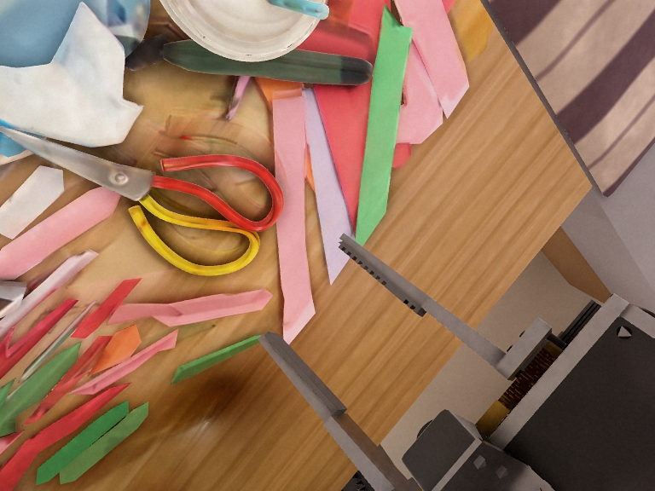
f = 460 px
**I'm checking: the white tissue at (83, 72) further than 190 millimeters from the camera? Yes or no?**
yes

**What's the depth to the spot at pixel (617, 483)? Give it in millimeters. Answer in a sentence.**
The camera is 151 millimeters from the spot at pixel (617, 483).

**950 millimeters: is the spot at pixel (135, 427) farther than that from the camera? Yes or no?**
no

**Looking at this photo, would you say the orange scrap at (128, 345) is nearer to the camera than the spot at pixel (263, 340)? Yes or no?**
no

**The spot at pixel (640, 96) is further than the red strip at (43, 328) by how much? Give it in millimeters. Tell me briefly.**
About 548 millimeters.

